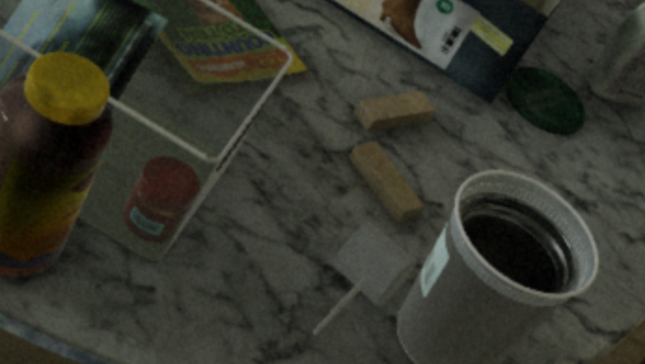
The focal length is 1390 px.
Prompt: Hey, how wide's the large plastic tub located at x=478, y=308? Answer in a sentence.
Response: The breadth of the large plastic tub located at x=478, y=308 is about 3.8 inches.

Prompt: How long is the large plastic tub located at x=478, y=308 physically? Answer in a sentence.
Response: The object referred to as the large plastic tub located at x=478, y=308 is roughly 6.5 inches long.

Prompt: How far does the large plastic tub located at x=478, y=308 lie from the point of view of this shot? Answer in a sentence.
Response: Along the camera's viewing axis, the large plastic tub located at x=478, y=308 is 39.3 inches out.

